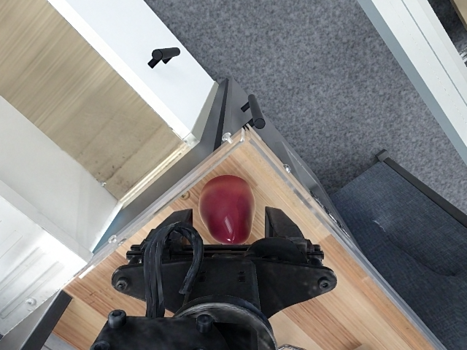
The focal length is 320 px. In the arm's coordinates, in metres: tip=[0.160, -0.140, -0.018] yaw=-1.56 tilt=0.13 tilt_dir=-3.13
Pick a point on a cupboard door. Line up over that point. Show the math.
Cupboard door: pixel (109, 31)
Going straight down, the gripper lands at: (229, 202)
Gap right in the image ≈ -0.126 m
Gap up in the image ≈ 0.118 m
Image right, in the arm's axes = (cos(yaw), sin(yaw)) = (cos(-1.56), sin(-1.56)) = (0.011, -1.000)
Image up, in the arm's axes = (-sin(yaw), cos(yaw)) = (1.000, 0.011)
Move = gap right × image right + gap up × image up = -0.126 × (0.011, -1.000) + 0.118 × (1.000, 0.011) = (0.117, 0.127) m
Target = tip + move = (0.160, -0.140) + (0.117, 0.127) = (0.277, -0.013) m
Length of the move = √(0.117² + 0.127²) = 0.173 m
Already lined up (within 0.02 m)? 0.173 ≥ 0.02, so no
